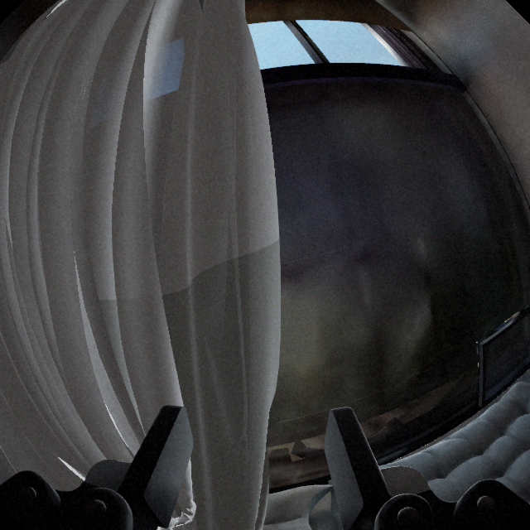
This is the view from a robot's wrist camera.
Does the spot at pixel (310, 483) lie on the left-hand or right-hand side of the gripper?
Going by the photo, right.
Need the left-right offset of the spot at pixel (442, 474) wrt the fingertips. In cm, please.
26.0cm to the right, roughly.
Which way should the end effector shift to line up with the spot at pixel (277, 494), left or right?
That's right.
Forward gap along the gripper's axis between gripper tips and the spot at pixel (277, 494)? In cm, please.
Estimated 14.1cm.
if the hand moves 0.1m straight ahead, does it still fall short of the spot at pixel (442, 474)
Nope.
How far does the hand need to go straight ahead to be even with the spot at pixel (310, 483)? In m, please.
The spot at pixel (310, 483): 0.196m.
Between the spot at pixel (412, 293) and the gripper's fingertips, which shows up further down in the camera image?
The gripper's fingertips are further down in the camera image.
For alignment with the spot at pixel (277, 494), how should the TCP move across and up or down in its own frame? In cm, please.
The gripper should go 2.2cm to the right and 32.1cm down.
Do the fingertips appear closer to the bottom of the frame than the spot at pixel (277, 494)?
Nope.
